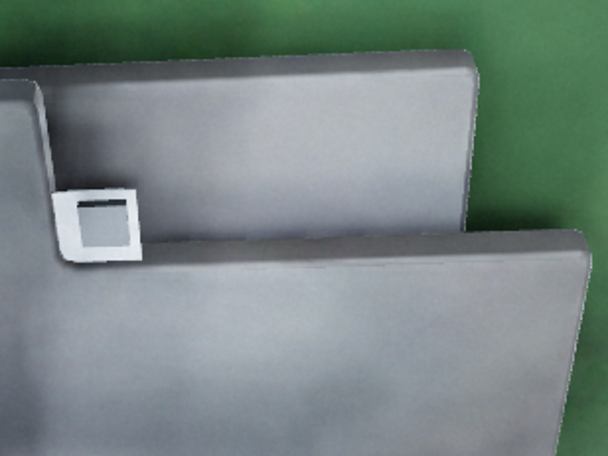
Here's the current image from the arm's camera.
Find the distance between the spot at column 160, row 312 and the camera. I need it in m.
0.128 metres from the camera.

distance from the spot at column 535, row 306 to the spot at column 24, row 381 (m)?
Somewhere around 0.053 metres.

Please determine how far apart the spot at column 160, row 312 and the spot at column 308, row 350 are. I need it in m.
Best guess: 0.016 metres.

